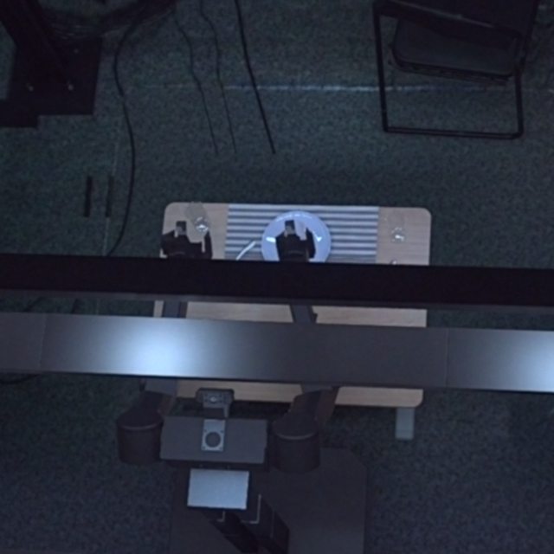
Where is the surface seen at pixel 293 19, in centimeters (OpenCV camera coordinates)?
(5.9, -94.9, 530.3)

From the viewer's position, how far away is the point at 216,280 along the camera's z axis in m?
2.348

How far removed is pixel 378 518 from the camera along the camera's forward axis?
15.285 ft

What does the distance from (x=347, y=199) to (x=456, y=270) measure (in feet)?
9.036

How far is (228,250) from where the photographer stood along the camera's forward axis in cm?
425.5

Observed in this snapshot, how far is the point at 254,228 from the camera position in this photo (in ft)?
14.002

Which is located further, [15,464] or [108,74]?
[108,74]

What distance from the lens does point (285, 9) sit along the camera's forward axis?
209.46 inches

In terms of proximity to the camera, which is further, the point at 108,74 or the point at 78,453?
the point at 108,74

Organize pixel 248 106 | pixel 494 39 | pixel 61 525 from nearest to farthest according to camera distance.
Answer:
pixel 494 39 < pixel 61 525 < pixel 248 106

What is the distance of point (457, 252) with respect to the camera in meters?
4.920

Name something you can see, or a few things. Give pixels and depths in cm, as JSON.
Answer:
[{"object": "folding chair", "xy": [431, 39], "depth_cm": 475.3}]

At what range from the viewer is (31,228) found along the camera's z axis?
5.167 metres

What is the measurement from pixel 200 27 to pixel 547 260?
1558 mm

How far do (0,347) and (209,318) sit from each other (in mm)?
1572

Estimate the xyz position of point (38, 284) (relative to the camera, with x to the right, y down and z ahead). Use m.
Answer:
(-0.396, 0.012, 2.388)

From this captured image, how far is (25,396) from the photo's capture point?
4.961 meters

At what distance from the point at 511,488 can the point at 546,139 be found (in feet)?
4.046
